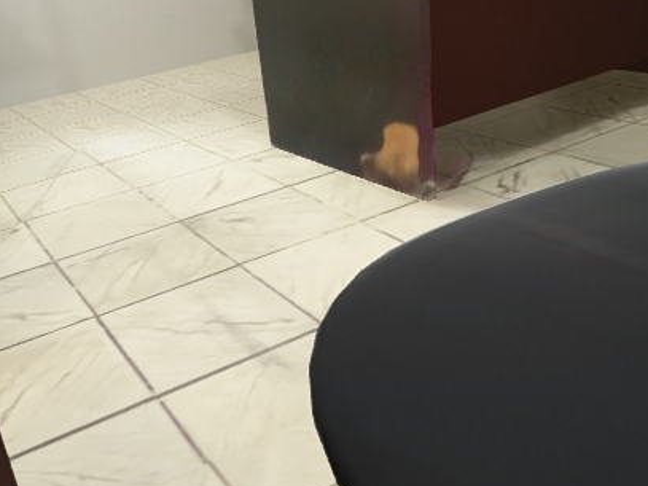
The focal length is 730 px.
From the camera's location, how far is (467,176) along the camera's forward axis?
1782 millimetres

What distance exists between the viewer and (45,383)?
44.58 inches

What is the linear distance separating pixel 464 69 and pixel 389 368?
139.4cm

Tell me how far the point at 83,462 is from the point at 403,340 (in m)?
0.764

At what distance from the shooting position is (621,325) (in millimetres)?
320

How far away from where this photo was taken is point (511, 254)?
0.388 m

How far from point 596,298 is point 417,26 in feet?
4.115

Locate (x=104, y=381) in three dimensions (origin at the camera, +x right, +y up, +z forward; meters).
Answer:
(-0.344, -0.216, 1.124)

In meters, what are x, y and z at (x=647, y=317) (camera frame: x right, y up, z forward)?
(0.134, -0.031, 0.323)

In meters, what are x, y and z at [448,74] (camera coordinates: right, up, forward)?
(0.262, 0.362, 1.587)

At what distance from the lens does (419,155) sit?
5.350 feet

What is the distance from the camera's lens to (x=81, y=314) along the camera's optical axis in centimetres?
132.5

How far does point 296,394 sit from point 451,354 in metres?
0.770

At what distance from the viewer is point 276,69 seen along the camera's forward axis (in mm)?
1998

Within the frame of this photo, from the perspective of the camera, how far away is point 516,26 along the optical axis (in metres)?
1.666

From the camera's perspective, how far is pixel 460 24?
1567 millimetres

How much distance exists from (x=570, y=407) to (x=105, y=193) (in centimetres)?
178.9
